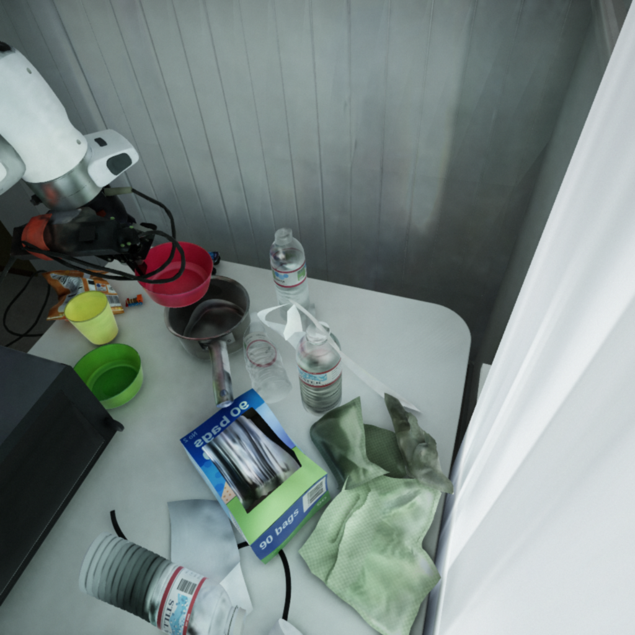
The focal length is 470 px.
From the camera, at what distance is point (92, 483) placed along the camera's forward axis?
717 mm

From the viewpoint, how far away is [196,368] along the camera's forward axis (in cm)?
84.7

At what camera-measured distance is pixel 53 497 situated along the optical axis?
2.050ft

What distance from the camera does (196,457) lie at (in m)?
0.652

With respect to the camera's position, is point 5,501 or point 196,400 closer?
point 5,501

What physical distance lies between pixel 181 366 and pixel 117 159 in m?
0.392

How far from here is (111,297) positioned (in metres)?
0.944

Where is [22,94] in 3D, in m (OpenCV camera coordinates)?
(-0.296, -0.223, 0.469)

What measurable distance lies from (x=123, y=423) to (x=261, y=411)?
0.856 ft

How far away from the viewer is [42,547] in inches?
25.98

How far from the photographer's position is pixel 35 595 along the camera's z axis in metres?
0.620

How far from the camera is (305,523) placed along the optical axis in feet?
2.152

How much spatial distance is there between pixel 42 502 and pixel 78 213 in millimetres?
376

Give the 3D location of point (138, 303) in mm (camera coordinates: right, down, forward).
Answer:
(-366, -29, 957)

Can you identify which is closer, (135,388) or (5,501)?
(5,501)

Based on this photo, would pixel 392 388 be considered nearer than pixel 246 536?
No

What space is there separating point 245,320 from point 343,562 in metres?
0.417
